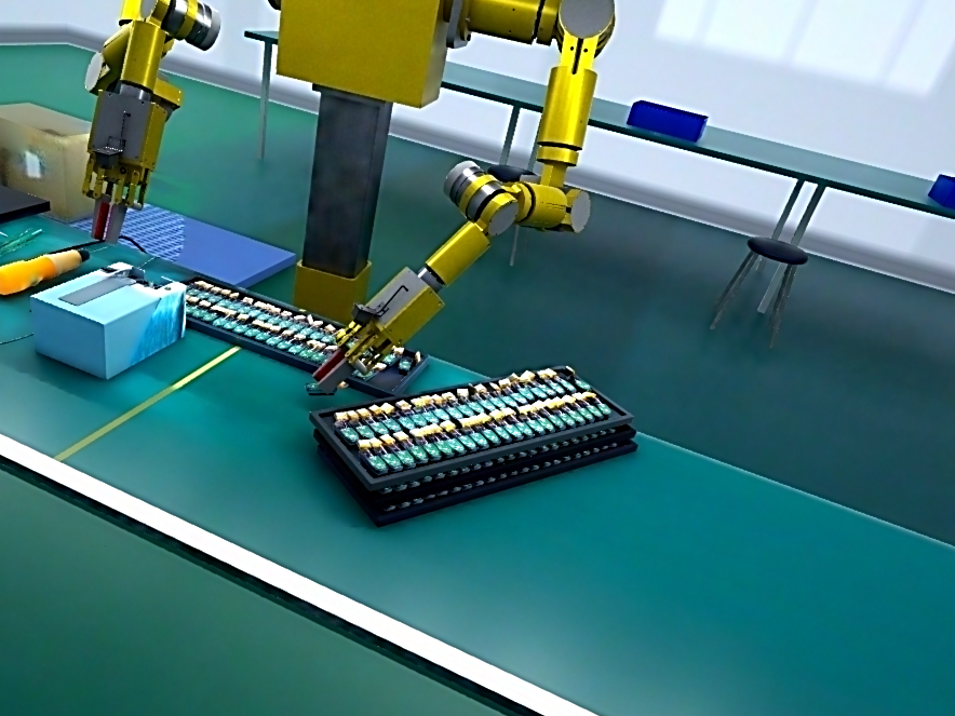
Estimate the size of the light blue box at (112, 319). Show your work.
Real size: about 23.3 cm
Edge pixels: (36, 350), (185, 291)
Size in pixels = sqrt((185 - 36)^2 + (350 - 291)^2) = 160 px
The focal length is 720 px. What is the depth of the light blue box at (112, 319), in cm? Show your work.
Distance = focal length * real size / size in pixels = 720 * 23.3 / 160 = 104.8 cm
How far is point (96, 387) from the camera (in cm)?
101.4
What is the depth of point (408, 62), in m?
1.33
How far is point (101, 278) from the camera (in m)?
1.10
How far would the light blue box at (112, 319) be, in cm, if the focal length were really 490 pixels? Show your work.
Distance = focal length * real size / size in pixels = 490 * 23.3 / 160 = 71.4 cm
